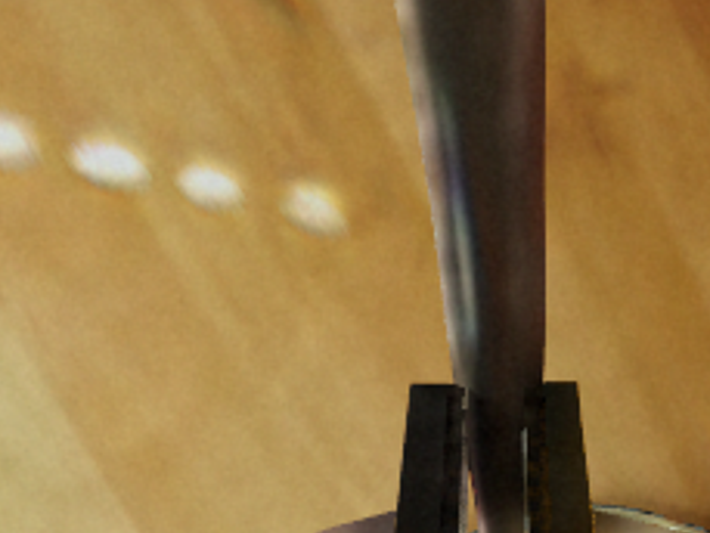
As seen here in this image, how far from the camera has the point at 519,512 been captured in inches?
7.58

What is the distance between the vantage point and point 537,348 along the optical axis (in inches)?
7.09

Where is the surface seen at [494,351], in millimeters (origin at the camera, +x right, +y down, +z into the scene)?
(16, 10, 179)

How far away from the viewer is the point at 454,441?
17.3 centimetres

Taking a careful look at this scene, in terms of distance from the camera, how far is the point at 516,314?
0.177 metres

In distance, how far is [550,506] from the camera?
16.1 cm

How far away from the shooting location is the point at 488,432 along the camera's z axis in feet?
0.609

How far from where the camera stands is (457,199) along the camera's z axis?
170 millimetres

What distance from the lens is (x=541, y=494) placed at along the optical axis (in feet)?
0.536

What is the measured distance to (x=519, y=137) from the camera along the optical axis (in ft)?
0.546
